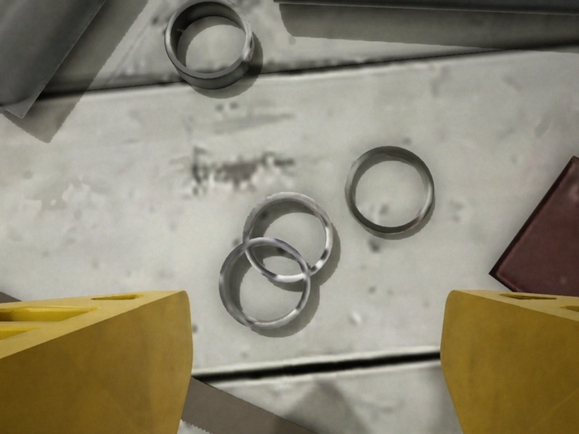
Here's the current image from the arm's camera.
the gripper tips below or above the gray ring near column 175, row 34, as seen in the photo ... below
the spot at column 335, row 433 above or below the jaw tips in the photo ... below
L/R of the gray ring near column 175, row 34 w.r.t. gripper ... left
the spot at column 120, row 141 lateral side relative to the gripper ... left
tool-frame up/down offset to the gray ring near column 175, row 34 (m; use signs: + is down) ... -0.052
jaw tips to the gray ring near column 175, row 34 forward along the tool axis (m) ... 0.102
